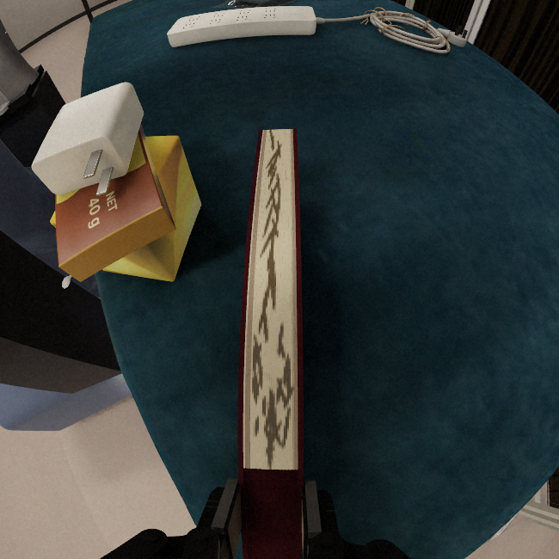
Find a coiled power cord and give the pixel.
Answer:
(448, 34)

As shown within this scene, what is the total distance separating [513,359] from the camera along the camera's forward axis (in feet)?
0.570

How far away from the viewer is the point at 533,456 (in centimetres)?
14.2

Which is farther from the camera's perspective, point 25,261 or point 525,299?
point 25,261

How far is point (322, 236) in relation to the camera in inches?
8.55

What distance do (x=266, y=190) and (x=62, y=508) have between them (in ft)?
4.050

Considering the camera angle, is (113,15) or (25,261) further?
(113,15)

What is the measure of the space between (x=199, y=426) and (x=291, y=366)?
0.283 ft

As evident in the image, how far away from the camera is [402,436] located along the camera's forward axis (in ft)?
0.530

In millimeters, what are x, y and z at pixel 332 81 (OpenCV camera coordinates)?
(59, -236, 300)

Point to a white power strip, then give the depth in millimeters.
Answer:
[296,22], 337 millimeters

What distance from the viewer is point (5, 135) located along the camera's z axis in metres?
0.406

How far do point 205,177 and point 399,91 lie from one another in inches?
9.97

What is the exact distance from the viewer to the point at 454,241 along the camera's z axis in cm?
21.3

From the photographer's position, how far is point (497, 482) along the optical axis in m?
0.140

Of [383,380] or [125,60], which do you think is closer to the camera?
[383,380]

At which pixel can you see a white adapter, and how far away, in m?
(104, 119), 0.112 m

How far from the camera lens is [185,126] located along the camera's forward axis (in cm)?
27.5

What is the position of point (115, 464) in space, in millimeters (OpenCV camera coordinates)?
(-521, 568, 719)

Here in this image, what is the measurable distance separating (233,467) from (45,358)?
0.313 meters
